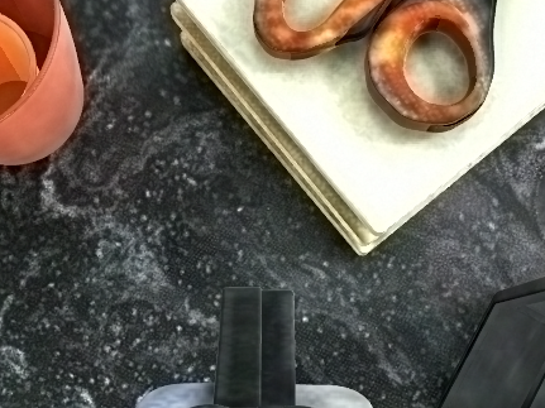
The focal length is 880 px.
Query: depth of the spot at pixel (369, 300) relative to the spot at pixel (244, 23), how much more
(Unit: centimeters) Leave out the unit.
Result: 4.4
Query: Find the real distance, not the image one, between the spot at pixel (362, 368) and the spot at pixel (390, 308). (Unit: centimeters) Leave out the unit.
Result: 2.4
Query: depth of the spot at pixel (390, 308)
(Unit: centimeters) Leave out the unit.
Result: 32.8
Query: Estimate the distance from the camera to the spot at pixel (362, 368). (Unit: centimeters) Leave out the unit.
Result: 32.5
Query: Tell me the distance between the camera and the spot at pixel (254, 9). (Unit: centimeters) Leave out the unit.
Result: 27.3
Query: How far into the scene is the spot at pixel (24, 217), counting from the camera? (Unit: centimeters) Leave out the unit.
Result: 33.6
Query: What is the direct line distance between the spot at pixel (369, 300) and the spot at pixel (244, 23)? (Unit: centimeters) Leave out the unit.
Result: 11.3
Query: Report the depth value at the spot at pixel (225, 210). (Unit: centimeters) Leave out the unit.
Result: 33.6
